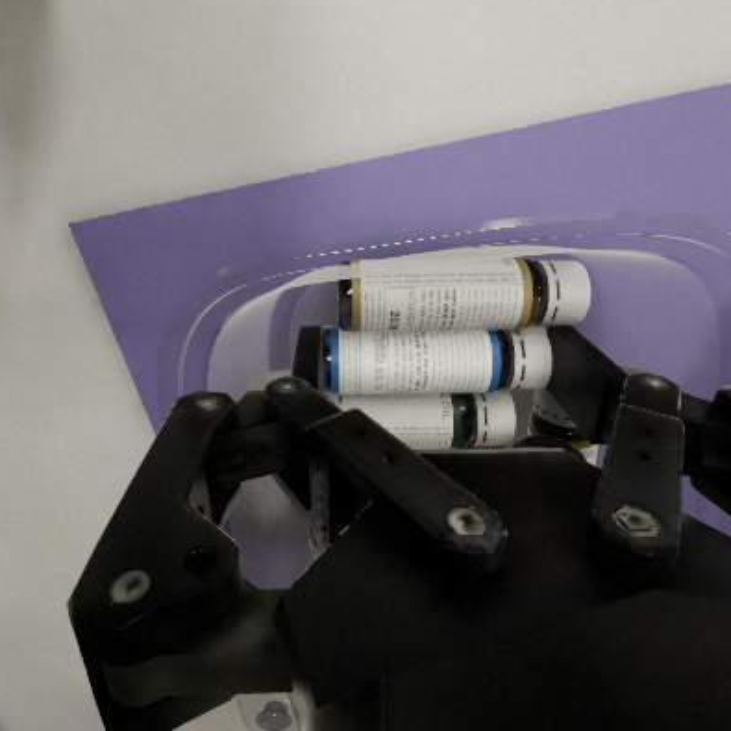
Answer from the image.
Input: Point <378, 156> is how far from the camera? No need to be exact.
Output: It's roughly 15 cm from the lens.
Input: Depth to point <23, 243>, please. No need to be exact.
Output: It's about 16 cm away.
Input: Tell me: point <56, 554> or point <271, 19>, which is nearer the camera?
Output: Point <271, 19> is closer to the camera.
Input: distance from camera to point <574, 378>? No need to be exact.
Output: Somewhere near 15 cm.
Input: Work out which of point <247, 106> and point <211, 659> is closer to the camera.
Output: Point <211, 659>, I think.
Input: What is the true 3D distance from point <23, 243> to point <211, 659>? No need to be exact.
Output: 16 cm or so.
